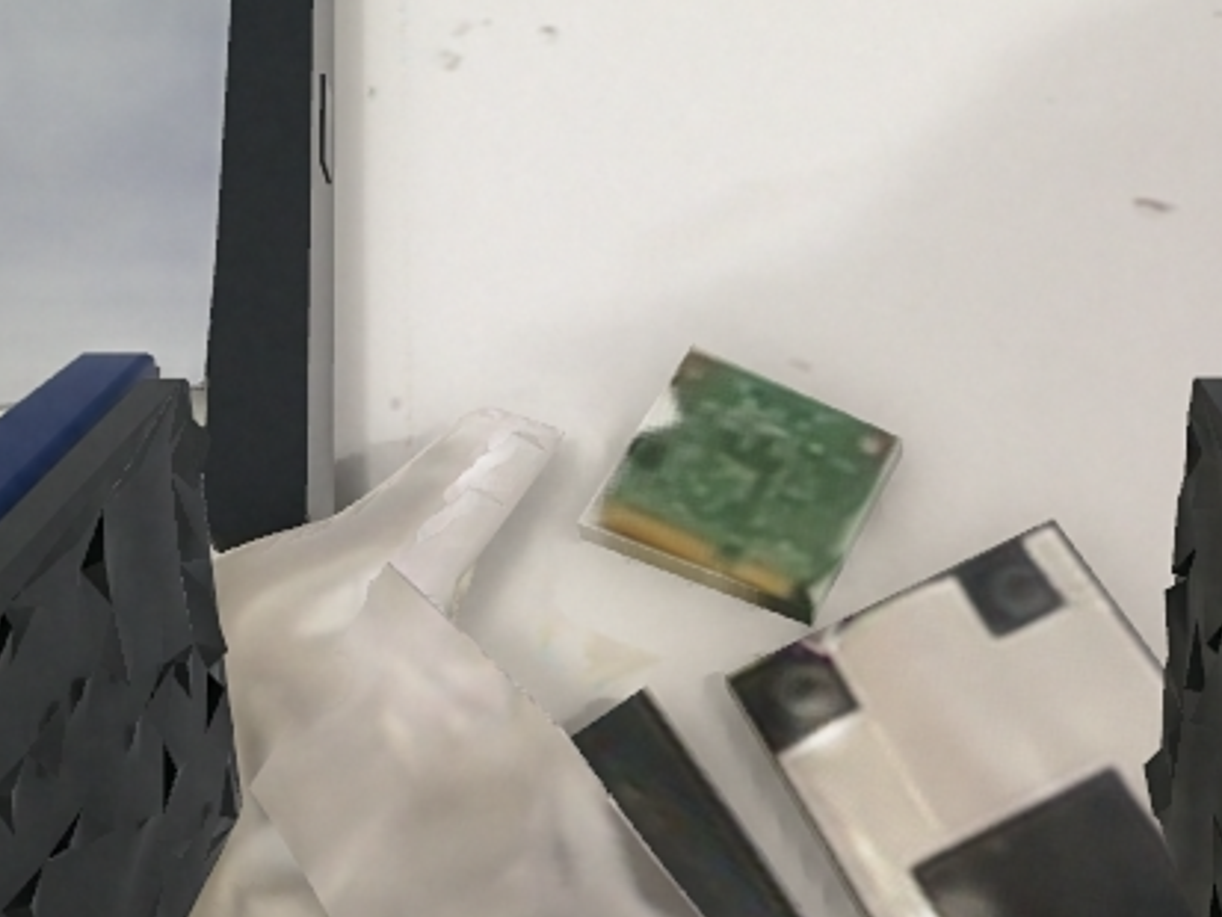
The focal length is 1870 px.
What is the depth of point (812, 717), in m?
0.195
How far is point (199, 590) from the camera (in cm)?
9.4
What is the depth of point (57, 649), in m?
0.075
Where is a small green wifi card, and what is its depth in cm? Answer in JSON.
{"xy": [726, 498], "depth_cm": 20.9}
